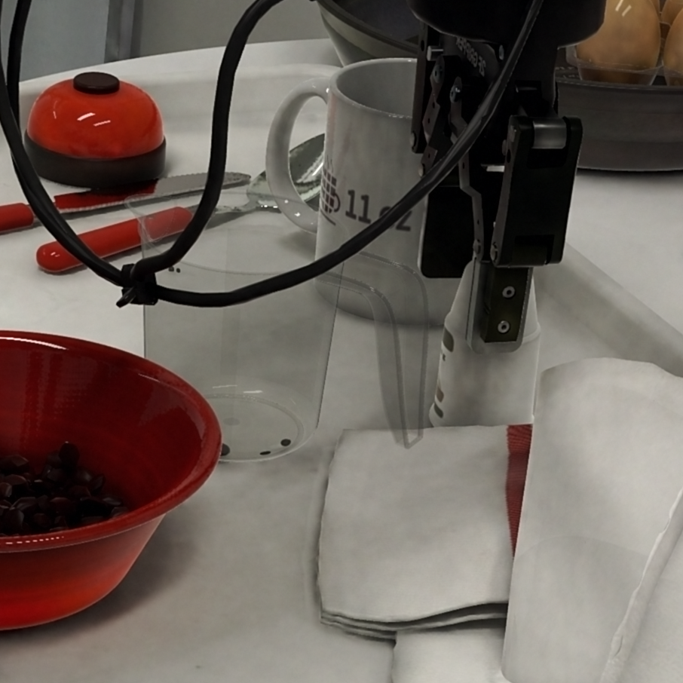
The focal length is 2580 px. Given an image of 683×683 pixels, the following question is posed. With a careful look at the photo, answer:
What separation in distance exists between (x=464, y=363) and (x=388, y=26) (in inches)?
20.28

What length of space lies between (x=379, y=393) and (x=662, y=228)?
10.27 inches

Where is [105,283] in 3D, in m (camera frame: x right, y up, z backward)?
(-0.105, 0.026, -1.149)

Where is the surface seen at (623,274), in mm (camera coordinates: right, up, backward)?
(133, 31, -1216)

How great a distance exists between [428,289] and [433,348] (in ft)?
0.094

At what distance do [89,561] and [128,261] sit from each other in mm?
334

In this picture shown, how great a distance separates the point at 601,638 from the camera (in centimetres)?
84.1

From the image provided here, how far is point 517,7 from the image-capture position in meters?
0.934

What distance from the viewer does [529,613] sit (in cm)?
85.9

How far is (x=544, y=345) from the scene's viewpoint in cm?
112.6

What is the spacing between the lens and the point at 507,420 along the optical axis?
1.032 m

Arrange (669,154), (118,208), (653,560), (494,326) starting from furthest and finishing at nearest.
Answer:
(669,154), (118,208), (494,326), (653,560)

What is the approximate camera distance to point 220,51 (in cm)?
146.3

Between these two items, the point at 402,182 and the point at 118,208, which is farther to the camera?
the point at 118,208

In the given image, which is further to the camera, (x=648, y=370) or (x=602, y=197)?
(x=602, y=197)

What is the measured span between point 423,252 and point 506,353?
0.058m

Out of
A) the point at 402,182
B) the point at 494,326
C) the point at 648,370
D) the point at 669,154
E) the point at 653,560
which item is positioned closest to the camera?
the point at 653,560

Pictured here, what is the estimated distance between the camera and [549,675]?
0.841 metres

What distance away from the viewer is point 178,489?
86.2 cm

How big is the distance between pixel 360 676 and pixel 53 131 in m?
0.454

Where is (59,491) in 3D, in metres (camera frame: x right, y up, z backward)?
(-0.104, -0.055, -0.948)

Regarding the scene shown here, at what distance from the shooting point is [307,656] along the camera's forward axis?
880mm

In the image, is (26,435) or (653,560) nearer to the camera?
(653,560)
